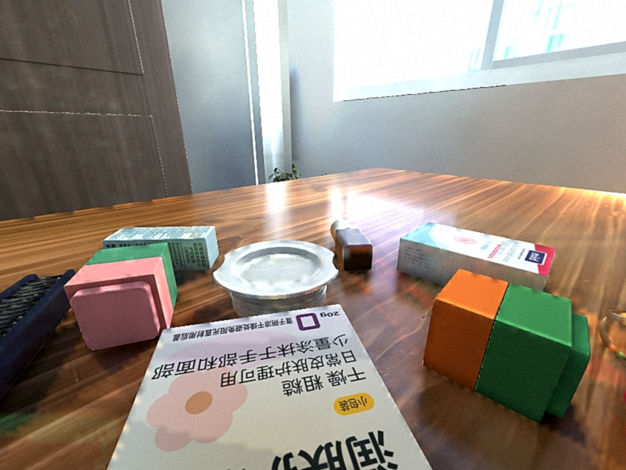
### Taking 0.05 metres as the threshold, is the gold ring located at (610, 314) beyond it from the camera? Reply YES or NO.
YES

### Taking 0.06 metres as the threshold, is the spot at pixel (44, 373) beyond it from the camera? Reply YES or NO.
YES

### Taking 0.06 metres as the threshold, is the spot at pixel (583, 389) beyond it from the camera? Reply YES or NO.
YES

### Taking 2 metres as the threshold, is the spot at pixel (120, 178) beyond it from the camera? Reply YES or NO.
NO

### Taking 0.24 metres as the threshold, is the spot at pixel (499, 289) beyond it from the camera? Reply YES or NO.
NO

